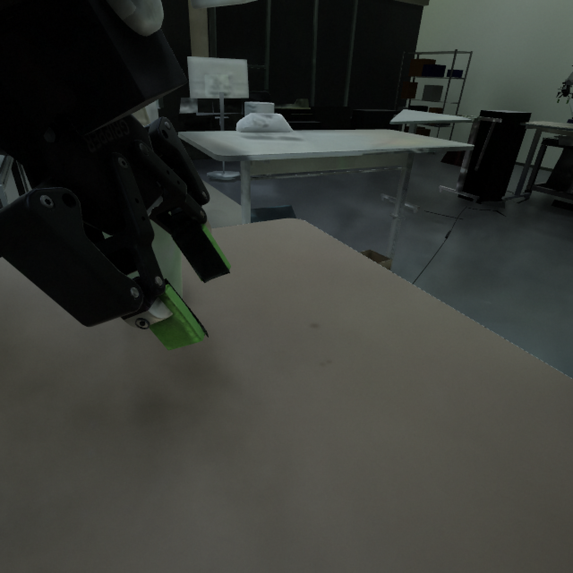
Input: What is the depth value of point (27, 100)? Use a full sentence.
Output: The estimated depth of point (27, 100) from the camera is 14.0 centimetres.
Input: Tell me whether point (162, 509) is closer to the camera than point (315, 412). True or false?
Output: true
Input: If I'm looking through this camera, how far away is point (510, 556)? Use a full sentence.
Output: Relative to the camera, point (510, 556) sits at a depth of 20.8 centimetres.
